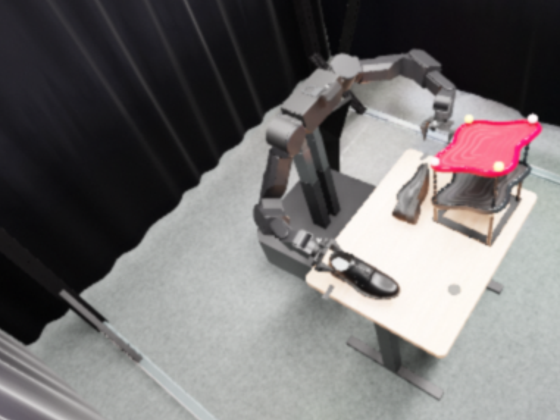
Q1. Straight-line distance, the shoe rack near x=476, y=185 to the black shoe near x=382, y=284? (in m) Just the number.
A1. 0.53

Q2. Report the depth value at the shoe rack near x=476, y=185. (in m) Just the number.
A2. 1.82

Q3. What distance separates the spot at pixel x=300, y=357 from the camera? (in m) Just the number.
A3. 2.47

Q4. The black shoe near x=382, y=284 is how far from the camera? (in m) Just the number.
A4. 1.73

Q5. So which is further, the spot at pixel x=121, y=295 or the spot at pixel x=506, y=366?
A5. spot at pixel x=121, y=295

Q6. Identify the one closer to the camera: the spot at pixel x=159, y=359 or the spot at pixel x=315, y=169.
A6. spot at pixel x=315, y=169

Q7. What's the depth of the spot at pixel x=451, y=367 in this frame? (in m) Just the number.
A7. 2.24

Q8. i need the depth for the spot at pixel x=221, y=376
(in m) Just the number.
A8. 2.52

